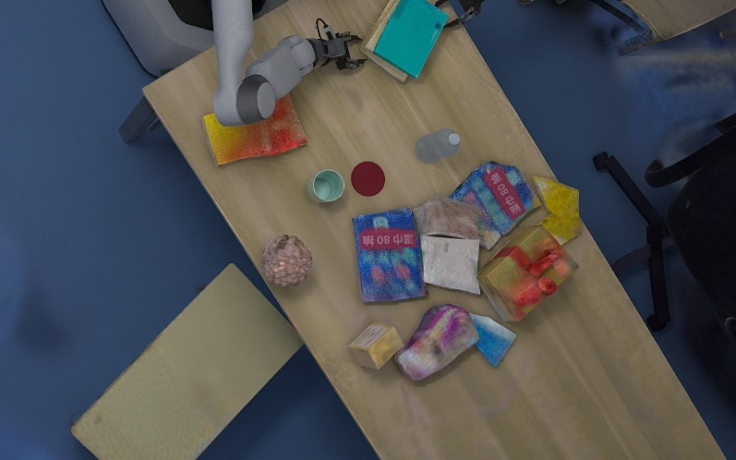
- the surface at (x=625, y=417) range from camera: 3.79 meters
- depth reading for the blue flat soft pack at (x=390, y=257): 3.60 meters
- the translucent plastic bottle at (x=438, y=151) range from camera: 3.53 meters
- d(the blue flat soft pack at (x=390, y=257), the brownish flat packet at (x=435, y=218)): 0.16 meters
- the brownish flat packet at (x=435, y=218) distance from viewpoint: 3.65 meters
